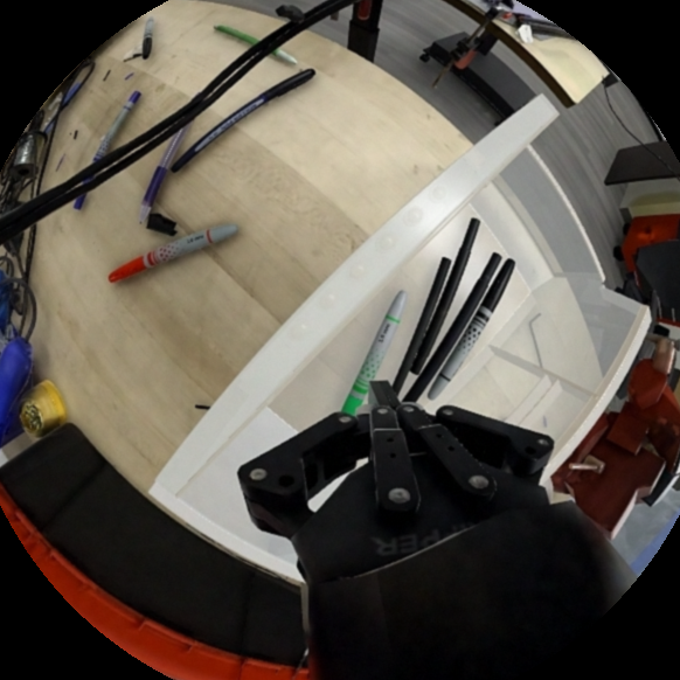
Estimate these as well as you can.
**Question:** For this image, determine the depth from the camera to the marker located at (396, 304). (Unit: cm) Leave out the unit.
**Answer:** 18.1

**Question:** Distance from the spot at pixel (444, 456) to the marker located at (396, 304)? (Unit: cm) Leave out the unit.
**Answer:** 12.2

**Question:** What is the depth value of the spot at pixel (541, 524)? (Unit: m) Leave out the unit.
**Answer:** 0.027

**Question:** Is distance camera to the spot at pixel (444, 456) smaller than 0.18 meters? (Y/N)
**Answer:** Y

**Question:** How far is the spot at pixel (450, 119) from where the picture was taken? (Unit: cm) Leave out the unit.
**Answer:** 92.3

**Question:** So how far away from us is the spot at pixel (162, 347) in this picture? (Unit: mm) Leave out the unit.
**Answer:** 193

